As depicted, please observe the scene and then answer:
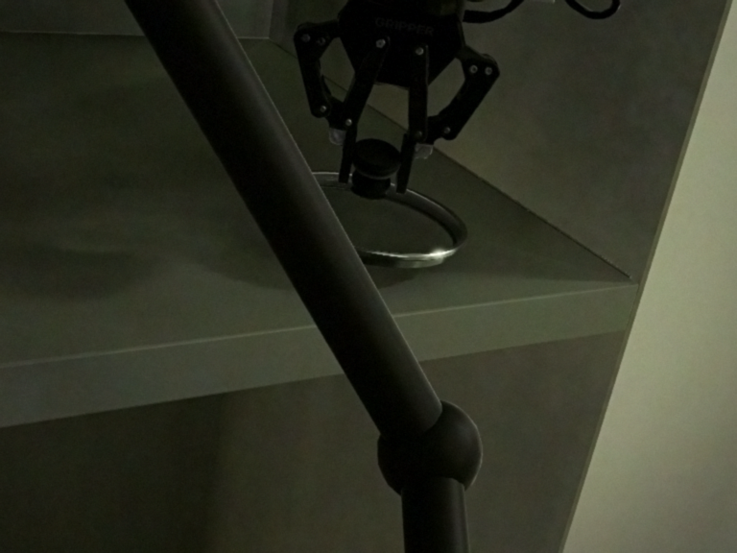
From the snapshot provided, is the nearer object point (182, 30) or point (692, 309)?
point (182, 30)

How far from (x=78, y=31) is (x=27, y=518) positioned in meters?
0.642

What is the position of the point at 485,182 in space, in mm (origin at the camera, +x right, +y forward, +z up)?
(101, 940, 81)

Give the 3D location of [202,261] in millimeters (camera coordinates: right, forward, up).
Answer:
(-108, 708, 10)

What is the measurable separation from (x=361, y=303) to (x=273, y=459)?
945 millimetres

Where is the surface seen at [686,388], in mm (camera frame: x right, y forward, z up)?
(314, 1069, -110)

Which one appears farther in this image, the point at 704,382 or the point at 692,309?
the point at 704,382

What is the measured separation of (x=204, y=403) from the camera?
146.7 cm

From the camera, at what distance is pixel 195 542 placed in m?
1.575

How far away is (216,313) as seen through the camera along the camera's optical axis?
0.647 m

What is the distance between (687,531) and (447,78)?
0.583m

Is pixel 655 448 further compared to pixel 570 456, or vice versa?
pixel 655 448

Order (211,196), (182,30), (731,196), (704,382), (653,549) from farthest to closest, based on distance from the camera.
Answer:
(653,549)
(704,382)
(731,196)
(211,196)
(182,30)

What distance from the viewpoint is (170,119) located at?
0.951 metres

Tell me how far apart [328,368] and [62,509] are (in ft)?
2.870

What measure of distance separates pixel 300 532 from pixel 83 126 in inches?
24.26

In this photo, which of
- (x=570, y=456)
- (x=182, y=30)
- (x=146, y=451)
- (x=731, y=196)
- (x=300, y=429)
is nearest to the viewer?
(x=182, y=30)

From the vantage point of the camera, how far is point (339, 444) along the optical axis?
120.8 cm

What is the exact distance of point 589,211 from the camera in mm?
835

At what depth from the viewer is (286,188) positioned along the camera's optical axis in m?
0.423

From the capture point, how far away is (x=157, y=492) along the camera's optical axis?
58.89 inches

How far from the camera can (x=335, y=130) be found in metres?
0.726

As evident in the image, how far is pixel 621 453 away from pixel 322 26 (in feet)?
1.856
